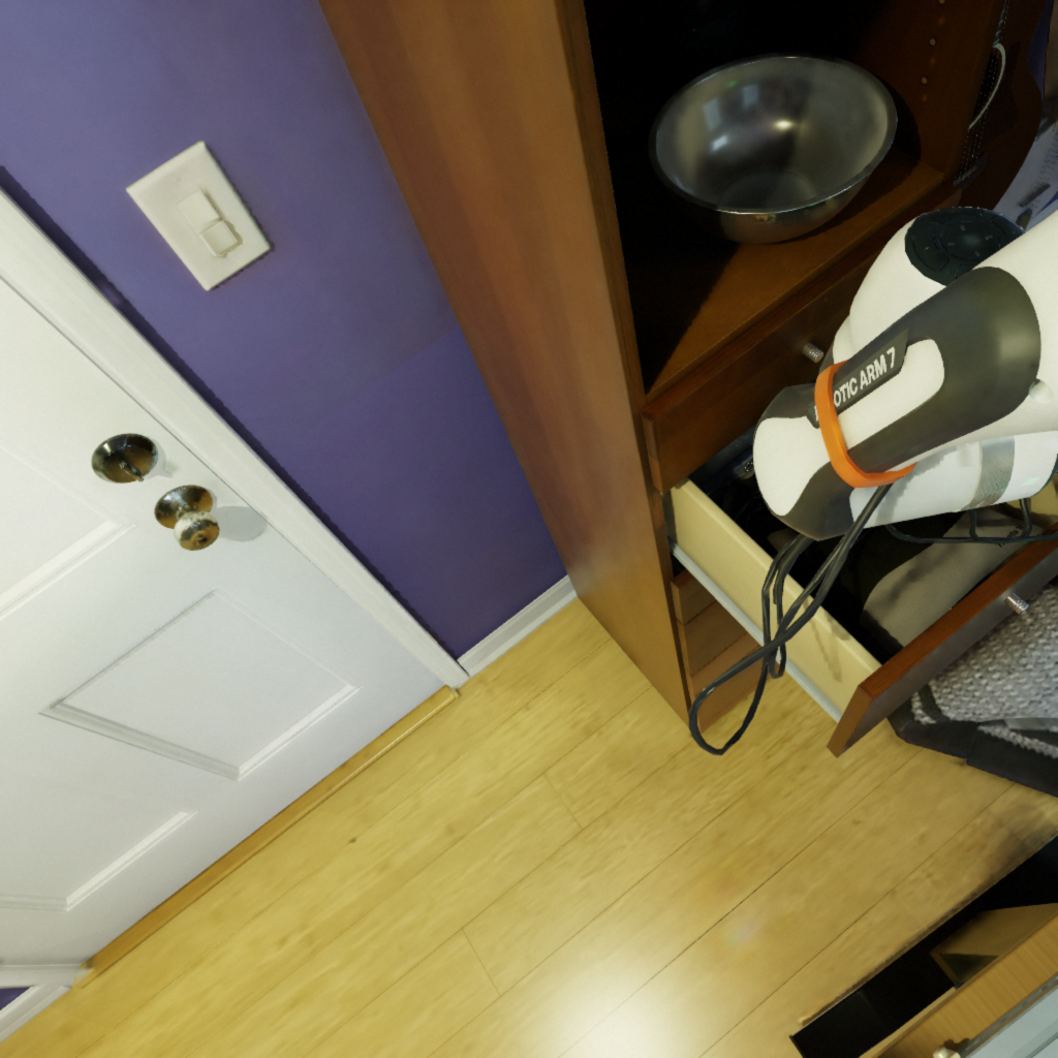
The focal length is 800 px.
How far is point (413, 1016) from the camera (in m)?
1.485
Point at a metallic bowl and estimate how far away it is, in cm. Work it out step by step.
Position in the image: (784, 145)
Edge pixels: (677, 205), (872, 75)
Size in the image = sqrt((872 - 677)^2 + (205 - 75)^2) = 234 px
True size ≈ 19.5 cm
Distance = focal length * true size / size in the image = 800 * 19.5 / 234 = 66.7 cm
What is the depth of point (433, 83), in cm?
56.9
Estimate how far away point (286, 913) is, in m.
1.622
